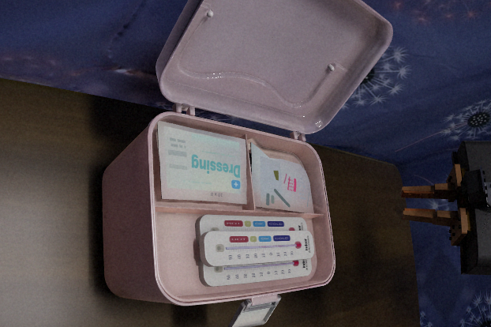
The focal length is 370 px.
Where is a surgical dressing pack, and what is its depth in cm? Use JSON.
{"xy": [218, 172], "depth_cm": 34.0}
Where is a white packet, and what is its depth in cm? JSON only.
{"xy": [268, 191], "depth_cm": 37.6}
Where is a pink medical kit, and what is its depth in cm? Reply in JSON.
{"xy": [303, 70], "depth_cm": 38.2}
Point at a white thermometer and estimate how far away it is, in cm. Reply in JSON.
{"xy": [219, 252], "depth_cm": 31.3}
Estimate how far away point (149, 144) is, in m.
0.298
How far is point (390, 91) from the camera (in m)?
0.461
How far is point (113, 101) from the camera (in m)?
0.445
